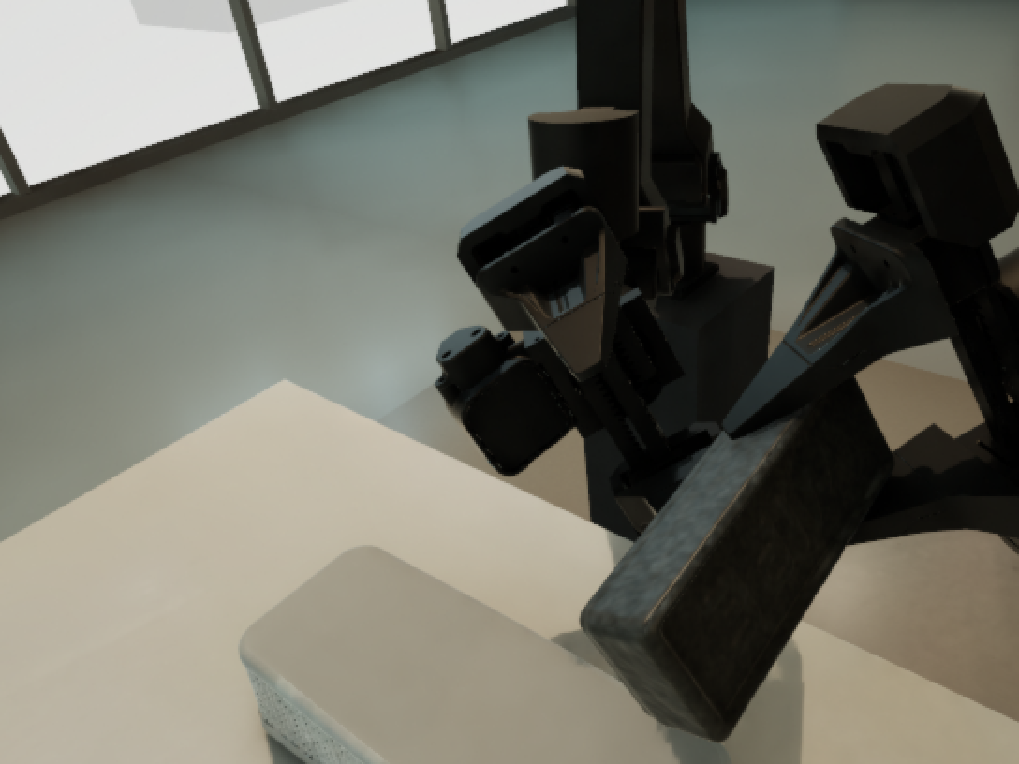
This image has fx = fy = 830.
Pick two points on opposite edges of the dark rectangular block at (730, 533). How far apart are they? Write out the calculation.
Actual span ≈ 5.6 cm
Endpoints: (670, 496), (820, 589)
Apparent span = sqrt((820 - 670)^2 + (589 - 496)^2) = 176 px
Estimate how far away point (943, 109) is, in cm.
21.3
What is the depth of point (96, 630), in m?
0.50
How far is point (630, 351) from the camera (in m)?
0.39
